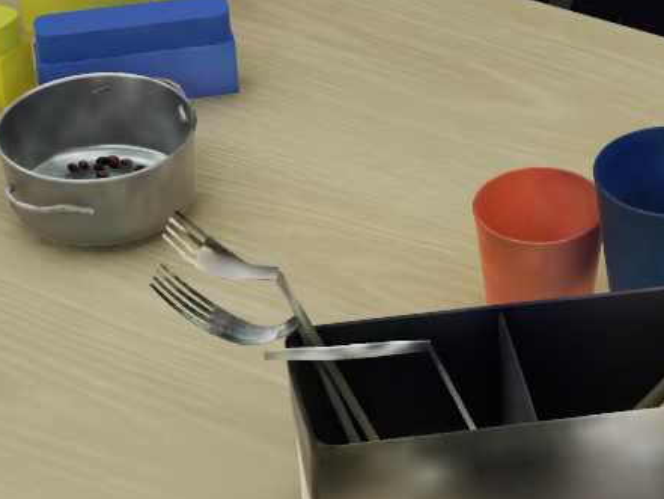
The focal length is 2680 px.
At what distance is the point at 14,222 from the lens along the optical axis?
1.633 meters

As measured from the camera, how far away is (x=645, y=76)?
5.705 ft

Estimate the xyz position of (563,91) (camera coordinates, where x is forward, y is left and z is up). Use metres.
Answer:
(1.728, -0.150, 0.102)

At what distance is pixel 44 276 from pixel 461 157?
0.897 feet

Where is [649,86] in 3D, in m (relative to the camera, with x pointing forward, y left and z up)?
(1.728, -0.206, 0.105)

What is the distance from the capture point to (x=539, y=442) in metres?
1.281

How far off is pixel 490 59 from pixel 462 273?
242mm

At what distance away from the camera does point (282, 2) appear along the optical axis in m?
1.837

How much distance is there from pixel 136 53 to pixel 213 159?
9.1cm

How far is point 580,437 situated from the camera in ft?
4.205

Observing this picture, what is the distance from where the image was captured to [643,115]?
5.578ft

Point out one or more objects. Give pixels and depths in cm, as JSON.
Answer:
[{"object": "metal pot", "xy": [136, 130], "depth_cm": 168.0}]

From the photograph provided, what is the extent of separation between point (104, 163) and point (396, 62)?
0.217 m

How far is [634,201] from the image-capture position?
1474 mm

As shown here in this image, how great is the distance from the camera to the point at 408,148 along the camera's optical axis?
1.681 meters
